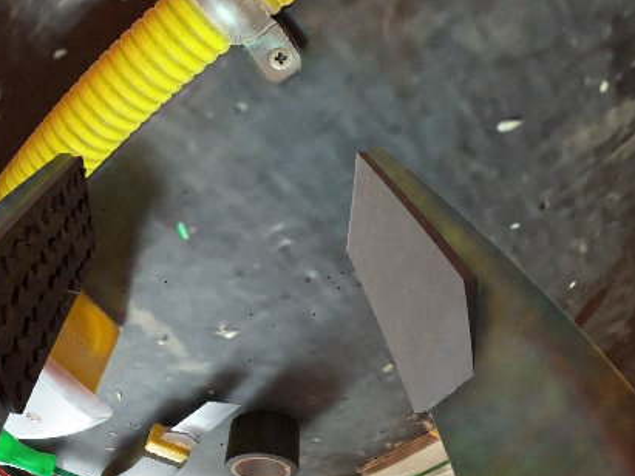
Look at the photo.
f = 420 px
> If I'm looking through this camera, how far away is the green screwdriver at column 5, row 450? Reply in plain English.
The distance between the lens and the green screwdriver at column 5, row 450 is 19.6 cm.
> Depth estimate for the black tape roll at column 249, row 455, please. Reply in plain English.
From the viewpoint of this photo, the black tape roll at column 249, row 455 is 19.2 cm away.
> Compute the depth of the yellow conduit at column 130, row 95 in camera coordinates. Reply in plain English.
Along the camera's viewing axis, the yellow conduit at column 130, row 95 is 10.2 cm out.
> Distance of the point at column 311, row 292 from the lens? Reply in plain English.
The point at column 311, row 292 lies at roughly 17.4 cm from the camera.
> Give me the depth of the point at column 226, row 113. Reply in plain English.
The photo places the point at column 226, row 113 at a depth of 13.3 cm.
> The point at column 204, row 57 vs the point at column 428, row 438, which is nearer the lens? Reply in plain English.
Comparing the point at column 204, row 57 with the point at column 428, row 438, the nearer to the camera is the point at column 204, row 57.
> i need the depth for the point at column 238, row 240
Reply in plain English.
The point at column 238, row 240 lies at roughly 15.9 cm from the camera.
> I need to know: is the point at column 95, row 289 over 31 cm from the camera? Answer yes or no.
No.
